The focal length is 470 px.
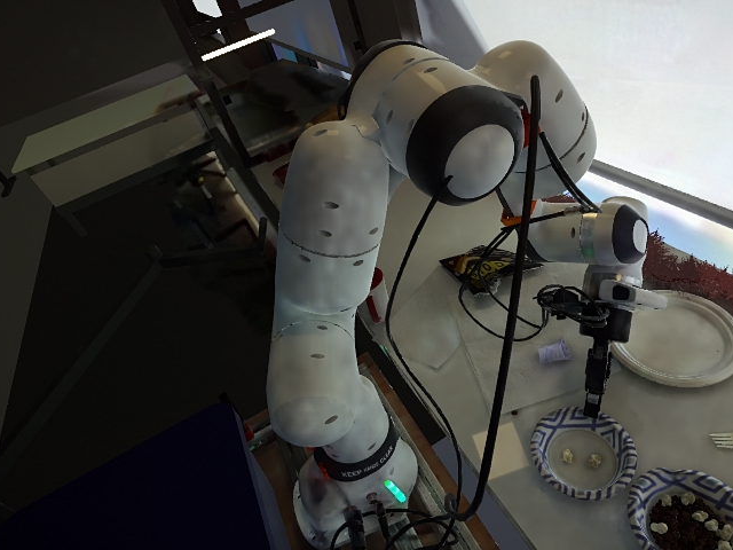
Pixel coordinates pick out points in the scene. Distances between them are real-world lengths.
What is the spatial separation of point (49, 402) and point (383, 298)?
70.1cm

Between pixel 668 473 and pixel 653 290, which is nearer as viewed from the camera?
pixel 668 473

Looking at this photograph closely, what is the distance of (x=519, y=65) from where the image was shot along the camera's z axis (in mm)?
435

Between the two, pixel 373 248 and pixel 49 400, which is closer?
pixel 373 248

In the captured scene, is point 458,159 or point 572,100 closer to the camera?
point 458,159

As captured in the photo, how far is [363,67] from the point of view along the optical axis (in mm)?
474

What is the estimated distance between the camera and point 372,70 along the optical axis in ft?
1.504

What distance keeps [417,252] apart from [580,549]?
0.766 m

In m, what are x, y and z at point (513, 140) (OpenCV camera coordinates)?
(0.125, -0.114, 0.389)

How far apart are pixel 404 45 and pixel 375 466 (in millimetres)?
573

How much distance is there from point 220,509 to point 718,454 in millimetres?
729

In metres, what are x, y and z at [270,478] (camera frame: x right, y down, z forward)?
(-0.187, 0.401, 0.933)

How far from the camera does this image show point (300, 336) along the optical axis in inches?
22.31

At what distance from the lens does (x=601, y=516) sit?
0.654 meters

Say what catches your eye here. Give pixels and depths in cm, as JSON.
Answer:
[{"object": "bowl", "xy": [566, 478], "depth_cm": 70.6}]

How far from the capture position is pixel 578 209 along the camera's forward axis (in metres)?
0.570

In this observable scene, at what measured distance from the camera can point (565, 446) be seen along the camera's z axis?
742 mm

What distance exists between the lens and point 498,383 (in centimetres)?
26.7
